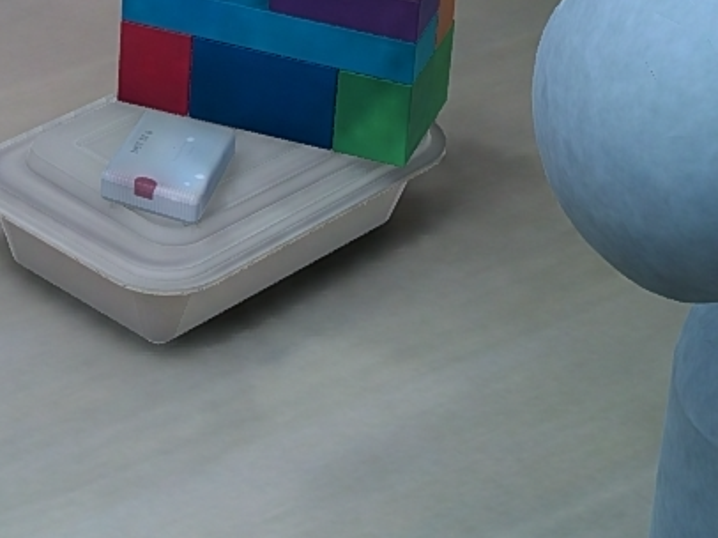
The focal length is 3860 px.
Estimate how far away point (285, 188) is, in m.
1.563
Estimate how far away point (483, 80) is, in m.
1.748
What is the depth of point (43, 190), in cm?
156.1
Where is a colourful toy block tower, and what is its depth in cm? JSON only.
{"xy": [246, 11], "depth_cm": 156.5}
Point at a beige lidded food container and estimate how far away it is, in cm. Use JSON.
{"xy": [131, 303], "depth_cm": 153.9}
